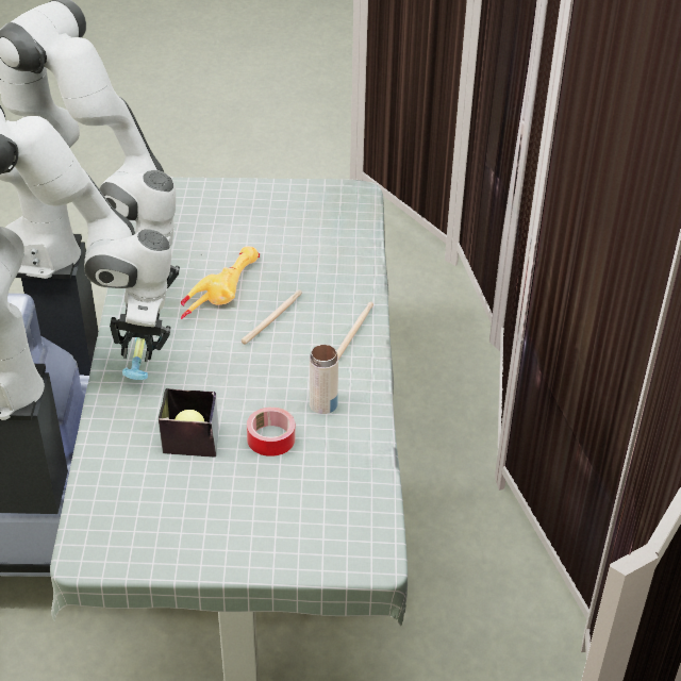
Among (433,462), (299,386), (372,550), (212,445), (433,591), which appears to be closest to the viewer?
(372,550)

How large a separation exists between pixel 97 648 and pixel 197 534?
32.66 inches

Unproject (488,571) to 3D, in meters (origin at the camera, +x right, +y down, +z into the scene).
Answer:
(0.401, 0.626, 3.370)

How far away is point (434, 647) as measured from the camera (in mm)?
3187

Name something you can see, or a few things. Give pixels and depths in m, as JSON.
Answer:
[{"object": "red tape roll", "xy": [271, 414], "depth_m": 2.729}, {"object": "orange rubber chicken", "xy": [226, 288], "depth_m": 3.020}, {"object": "black box", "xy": [206, 442], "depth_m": 2.653}]

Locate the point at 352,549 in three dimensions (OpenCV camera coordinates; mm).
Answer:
(24, 419, 2496)

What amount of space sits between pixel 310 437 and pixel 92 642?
92.1 centimetres

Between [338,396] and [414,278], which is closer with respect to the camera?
[338,396]

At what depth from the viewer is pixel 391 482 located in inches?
103.58

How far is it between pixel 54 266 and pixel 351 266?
747 mm

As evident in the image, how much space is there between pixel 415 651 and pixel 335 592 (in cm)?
82.6

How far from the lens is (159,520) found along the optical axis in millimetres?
2545

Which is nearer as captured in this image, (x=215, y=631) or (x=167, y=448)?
(x=167, y=448)

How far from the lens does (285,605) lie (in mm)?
2462

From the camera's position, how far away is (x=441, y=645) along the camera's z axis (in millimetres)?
3193

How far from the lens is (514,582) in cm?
334.5

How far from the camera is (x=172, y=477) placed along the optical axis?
2.635 metres

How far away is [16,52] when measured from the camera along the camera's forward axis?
2.643 meters
